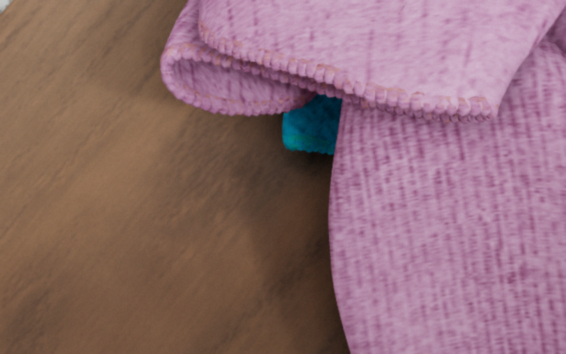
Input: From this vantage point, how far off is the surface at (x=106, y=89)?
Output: Approximately 57.2 cm
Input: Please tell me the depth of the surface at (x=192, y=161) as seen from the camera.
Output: Approximately 56.0 cm
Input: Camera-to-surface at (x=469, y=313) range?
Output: Approximately 49.6 cm
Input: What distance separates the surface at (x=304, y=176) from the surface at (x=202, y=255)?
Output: Approximately 3.6 cm
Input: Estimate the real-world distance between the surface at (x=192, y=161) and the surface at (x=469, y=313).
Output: Approximately 10.1 cm
